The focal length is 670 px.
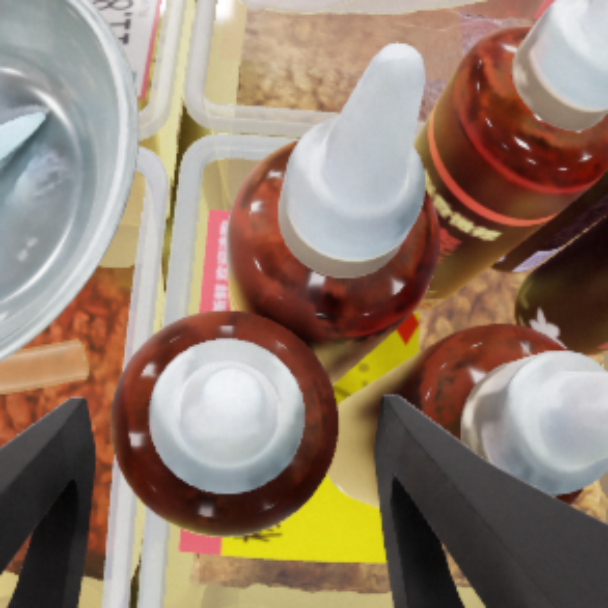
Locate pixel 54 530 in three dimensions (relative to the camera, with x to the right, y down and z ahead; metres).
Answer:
(-0.039, 0.037, 0.098)

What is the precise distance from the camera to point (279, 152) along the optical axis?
0.502ft

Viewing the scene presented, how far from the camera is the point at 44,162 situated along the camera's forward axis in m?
0.299

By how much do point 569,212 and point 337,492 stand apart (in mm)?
149

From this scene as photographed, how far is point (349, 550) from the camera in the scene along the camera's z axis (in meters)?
0.276

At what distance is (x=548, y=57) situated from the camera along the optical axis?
13.8 centimetres

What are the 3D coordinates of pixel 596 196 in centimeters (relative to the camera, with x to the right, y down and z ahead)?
(10.2, -3.6, 21.7)

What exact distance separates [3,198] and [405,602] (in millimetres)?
270

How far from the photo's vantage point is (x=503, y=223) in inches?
7.36

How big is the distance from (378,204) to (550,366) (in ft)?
0.141

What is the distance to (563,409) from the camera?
103mm

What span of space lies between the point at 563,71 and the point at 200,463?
0.112 metres

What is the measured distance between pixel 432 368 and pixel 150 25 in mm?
268

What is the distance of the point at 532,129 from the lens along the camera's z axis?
156 millimetres

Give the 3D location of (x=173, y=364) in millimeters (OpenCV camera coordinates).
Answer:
(-22, 10, 111)

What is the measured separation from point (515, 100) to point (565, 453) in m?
0.091

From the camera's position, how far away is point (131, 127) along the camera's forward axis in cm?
24.1

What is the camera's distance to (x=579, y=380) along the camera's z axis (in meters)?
0.104
